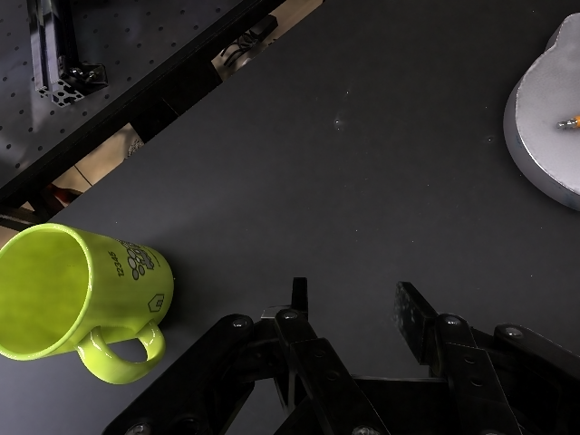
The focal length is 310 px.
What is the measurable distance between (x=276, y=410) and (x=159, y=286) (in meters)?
0.136

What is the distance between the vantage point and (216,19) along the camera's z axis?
33.2 centimetres

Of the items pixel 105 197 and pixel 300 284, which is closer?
pixel 300 284

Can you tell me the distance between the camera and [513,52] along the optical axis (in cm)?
27.7

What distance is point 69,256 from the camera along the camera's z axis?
0.848 ft

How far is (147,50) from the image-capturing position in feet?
1.112

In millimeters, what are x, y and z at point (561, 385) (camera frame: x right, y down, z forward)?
(78, 48, 90)

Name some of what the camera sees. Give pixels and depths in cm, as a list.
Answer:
- lime-green mug (86, 304): 18.9 cm

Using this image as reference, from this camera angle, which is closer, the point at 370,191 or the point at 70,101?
the point at 370,191

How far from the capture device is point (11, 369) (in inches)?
11.62

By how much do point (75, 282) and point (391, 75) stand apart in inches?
13.48

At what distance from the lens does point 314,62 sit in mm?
314

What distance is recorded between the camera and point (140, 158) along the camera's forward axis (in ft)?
1.069

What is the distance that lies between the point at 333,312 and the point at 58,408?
0.848ft

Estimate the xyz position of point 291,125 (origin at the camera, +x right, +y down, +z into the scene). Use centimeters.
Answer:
(0.1, -8.9, 30.1)

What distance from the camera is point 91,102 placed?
1.099ft

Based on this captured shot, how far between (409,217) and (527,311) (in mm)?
105

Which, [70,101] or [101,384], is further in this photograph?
[70,101]
